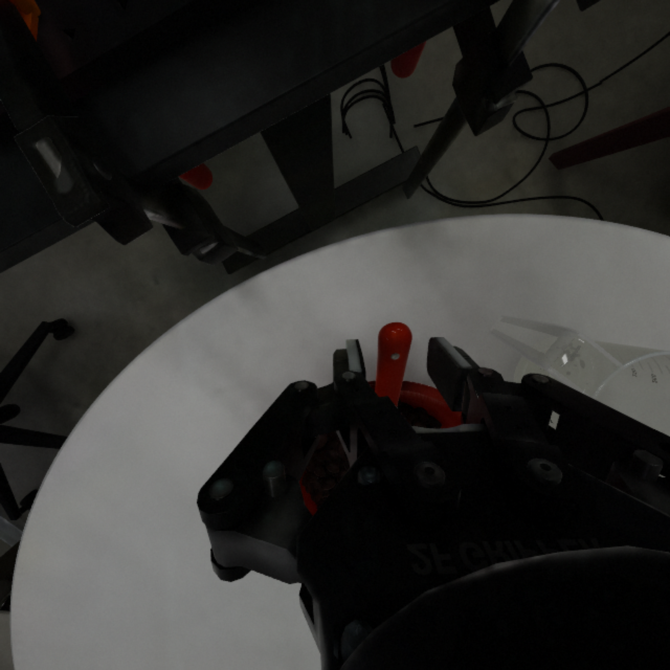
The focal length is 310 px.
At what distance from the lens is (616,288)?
0.246m

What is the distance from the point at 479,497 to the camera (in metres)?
0.074

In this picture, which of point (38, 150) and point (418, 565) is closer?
point (418, 565)

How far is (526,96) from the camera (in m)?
0.888

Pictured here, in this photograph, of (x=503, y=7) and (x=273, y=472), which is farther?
(x=503, y=7)

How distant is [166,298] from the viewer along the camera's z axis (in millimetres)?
980

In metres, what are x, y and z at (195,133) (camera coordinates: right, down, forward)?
(-0.065, -0.093, 0.145)

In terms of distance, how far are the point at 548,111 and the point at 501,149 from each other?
0.158 meters

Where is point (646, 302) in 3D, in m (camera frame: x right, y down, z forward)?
(0.247, -0.026, 0.249)

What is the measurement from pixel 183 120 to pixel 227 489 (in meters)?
0.159

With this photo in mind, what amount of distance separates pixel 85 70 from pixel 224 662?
472 mm

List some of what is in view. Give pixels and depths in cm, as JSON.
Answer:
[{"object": "red handled spoon", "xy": [388, 376], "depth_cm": 17.5}, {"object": "office chair", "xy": [63, 327], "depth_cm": 95.5}]

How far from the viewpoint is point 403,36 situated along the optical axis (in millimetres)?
142

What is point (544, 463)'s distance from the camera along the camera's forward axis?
0.070 meters

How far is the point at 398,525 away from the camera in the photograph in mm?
68

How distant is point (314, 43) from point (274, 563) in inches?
7.62

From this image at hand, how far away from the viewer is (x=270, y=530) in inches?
2.87

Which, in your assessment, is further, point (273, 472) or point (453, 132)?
point (453, 132)
